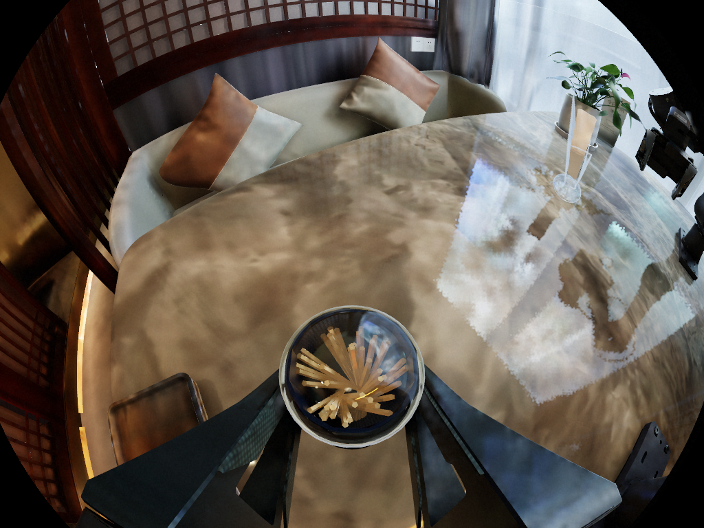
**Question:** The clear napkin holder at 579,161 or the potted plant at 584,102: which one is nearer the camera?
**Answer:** clear napkin holder

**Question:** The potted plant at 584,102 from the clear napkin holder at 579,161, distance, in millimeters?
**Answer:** 478

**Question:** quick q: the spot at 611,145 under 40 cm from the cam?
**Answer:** no

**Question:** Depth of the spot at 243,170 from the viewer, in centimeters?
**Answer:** 84.0

